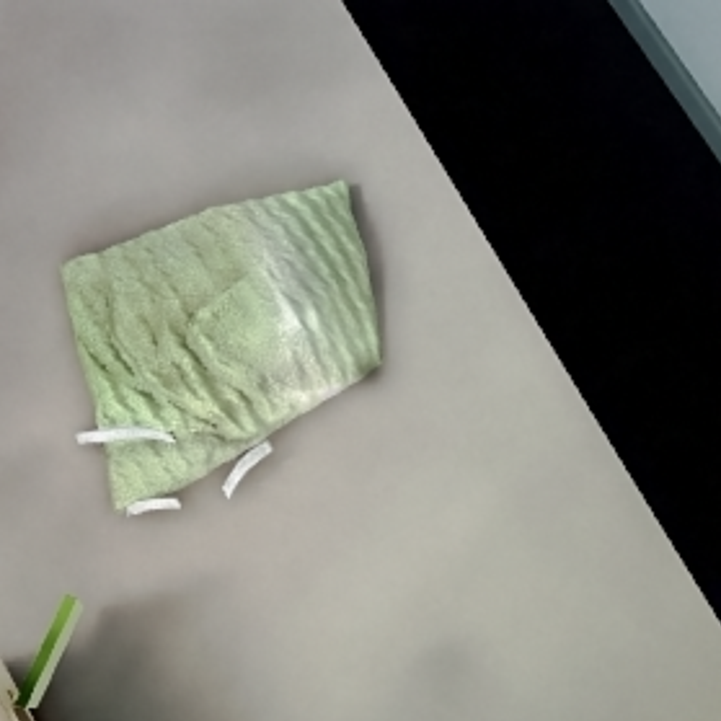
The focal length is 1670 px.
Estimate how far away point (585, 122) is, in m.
1.424
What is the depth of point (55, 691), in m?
0.939
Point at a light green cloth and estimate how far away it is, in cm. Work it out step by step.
Position in the image: (174, 321)
Endpoints: (88, 380), (377, 320)
Size in pixels = √((377 − 88)² + (380 − 320)²) = 295 px
Real size ≈ 16.8 cm
Depth = focal length × real size / size in pixels = 1670 × 16.8 / 295 = 95.1 cm
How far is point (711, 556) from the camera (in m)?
1.407
